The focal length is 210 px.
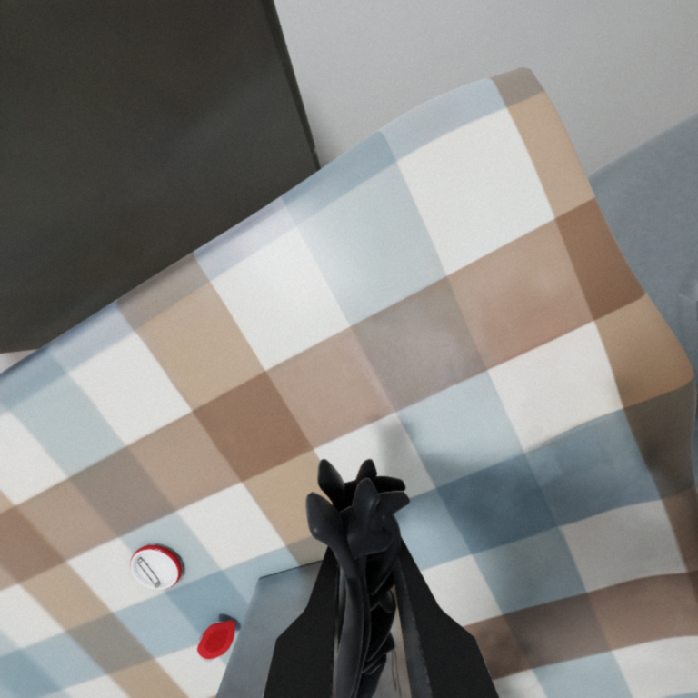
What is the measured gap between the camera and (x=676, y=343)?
0.124 meters

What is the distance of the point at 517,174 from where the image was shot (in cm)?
11.0

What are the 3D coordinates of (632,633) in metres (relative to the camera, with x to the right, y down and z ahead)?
(0.221, 0.222, 0.161)

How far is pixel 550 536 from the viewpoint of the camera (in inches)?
5.91

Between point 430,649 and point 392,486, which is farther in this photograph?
point 392,486

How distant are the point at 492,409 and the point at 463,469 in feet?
0.156

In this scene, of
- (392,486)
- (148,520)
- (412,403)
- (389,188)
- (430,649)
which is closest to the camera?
(430,649)

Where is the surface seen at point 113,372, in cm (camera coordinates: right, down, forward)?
(-16.6, 1.6, 14.6)

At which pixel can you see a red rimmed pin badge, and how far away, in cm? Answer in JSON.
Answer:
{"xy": [145, 563], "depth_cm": 17.3}

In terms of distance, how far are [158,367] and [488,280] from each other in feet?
0.724

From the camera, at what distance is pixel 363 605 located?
61 millimetres

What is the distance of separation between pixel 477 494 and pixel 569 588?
109mm

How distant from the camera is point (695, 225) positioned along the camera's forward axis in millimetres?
247

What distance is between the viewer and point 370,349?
0.132 meters

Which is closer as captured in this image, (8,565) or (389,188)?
(389,188)

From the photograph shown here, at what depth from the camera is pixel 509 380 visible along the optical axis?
0.429ft

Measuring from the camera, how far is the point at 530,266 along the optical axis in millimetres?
118

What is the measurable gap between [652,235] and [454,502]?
1.317 ft

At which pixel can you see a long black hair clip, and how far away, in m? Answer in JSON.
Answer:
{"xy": [352, 538], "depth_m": 0.056}
